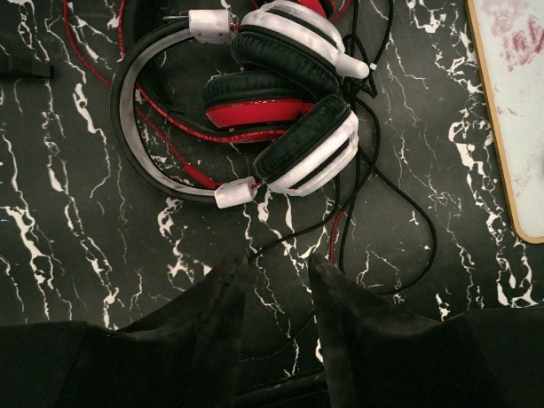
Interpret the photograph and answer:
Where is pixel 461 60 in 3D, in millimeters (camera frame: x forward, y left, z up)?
(329, -193, 145)

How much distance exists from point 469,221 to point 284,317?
0.223 meters

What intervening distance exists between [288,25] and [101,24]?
21.7 centimetres

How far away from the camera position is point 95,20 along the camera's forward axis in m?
0.333

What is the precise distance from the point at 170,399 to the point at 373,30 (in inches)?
14.30

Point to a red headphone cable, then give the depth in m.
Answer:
(194, 175), 0.340 m

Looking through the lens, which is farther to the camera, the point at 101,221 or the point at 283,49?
the point at 101,221

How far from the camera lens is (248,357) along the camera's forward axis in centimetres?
36.4

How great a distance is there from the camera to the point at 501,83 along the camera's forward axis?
0.326 metres

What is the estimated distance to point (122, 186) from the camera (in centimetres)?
34.9

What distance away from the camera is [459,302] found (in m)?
0.353

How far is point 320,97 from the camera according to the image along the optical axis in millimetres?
269

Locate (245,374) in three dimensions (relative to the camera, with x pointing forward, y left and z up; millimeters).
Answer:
(366, 29, -190)

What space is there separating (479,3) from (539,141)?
15.0cm

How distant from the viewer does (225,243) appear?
1.156 ft

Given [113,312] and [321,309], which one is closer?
[321,309]

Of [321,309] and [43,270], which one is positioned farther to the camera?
[43,270]

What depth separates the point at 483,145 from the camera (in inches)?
13.26
